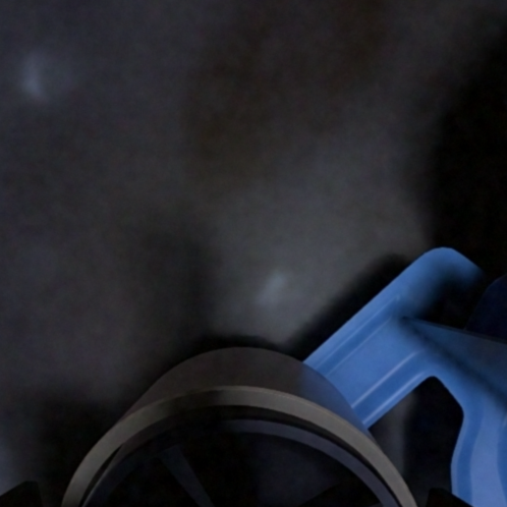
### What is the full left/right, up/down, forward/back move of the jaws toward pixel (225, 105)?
Left: 0.004 m, up: 0.104 m, forward: 0.100 m.

